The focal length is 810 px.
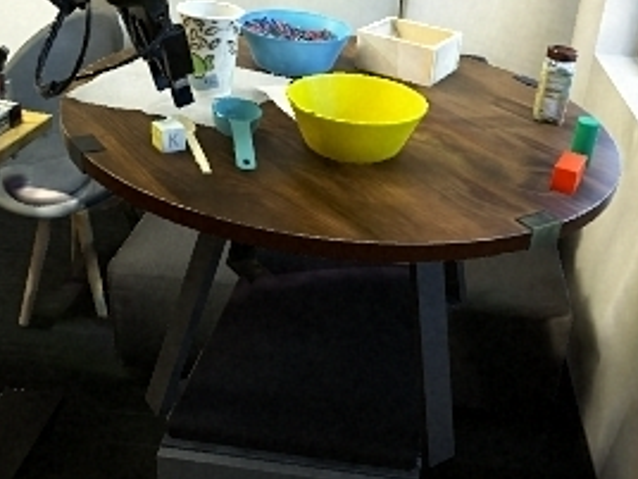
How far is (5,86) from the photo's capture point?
5.116 feet

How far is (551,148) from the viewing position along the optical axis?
109.4cm

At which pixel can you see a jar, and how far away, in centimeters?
(551, 110), 116.5 centimeters

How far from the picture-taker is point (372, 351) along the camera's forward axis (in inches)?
52.52

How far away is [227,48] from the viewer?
1106 millimetres

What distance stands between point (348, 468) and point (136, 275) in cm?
101.1

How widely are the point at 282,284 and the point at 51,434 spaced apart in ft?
2.740

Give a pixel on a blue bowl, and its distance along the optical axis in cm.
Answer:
[301,56], 121.6 cm

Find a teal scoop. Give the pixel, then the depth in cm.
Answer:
(232, 108), 105.3 cm

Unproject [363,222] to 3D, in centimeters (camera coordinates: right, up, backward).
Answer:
(4.9, 1.8, -86.3)

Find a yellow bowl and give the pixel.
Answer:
(336, 129)

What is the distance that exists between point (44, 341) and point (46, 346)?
2.5cm

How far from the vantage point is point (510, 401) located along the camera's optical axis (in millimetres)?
2036

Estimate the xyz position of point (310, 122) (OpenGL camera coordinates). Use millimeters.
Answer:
(-7, 137, -960)

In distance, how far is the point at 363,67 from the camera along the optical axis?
4.315 ft

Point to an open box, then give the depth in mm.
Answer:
(420, 48), 1254 mm

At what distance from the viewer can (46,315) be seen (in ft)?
8.064

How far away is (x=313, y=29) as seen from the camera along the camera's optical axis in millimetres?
1341
